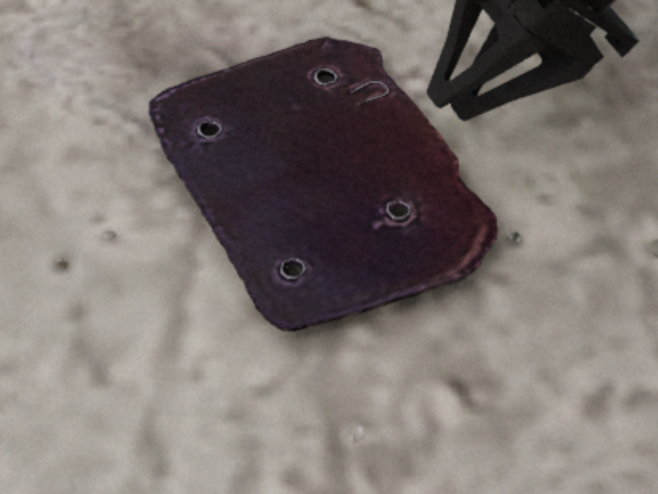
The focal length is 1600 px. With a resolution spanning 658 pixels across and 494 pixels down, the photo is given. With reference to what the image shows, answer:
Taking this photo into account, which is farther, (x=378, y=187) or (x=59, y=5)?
(x=59, y=5)

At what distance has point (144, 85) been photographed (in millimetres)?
973

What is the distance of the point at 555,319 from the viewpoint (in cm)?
86.3

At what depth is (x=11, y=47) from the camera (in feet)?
3.256

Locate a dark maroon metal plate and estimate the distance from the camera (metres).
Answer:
[290, 139], 0.933 metres

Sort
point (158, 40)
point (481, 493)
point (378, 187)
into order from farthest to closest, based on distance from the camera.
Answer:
point (158, 40), point (378, 187), point (481, 493)

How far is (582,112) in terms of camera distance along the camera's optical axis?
971mm

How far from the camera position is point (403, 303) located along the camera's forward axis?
866 mm

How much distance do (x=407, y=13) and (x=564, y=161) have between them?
15.8 cm

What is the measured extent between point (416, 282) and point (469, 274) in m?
0.030

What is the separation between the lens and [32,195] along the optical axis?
90.9cm

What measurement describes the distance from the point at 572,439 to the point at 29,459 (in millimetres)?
273

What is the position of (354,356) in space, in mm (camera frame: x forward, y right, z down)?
(841, 13, 57)

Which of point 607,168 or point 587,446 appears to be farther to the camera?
point 607,168

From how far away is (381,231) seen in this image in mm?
887

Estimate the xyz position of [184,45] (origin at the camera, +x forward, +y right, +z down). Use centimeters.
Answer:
(99.9, -9.1, -12.7)

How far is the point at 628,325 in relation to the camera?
0.862 meters

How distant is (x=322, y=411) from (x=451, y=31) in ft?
0.794
